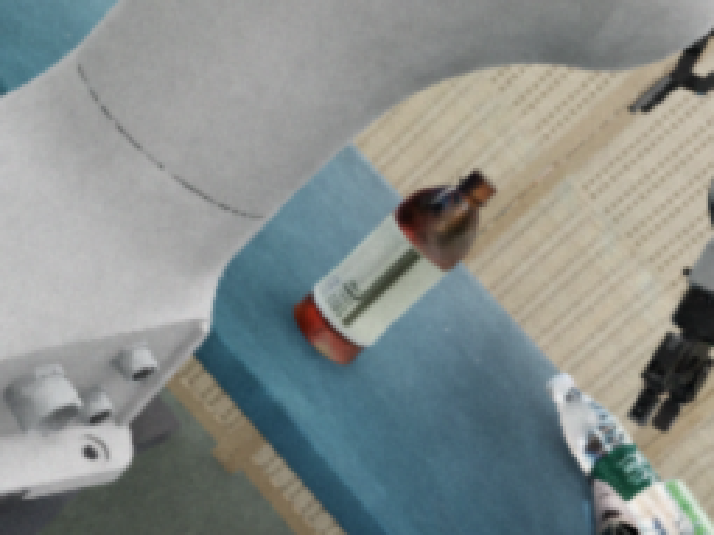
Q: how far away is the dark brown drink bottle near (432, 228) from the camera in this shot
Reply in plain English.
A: From where the picture was taken, the dark brown drink bottle near (432, 228) is about 65.1 cm away.
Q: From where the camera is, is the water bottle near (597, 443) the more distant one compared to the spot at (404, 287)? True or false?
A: true
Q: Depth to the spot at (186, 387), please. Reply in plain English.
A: Along the camera's viewing axis, the spot at (186, 387) is 179.3 cm out.
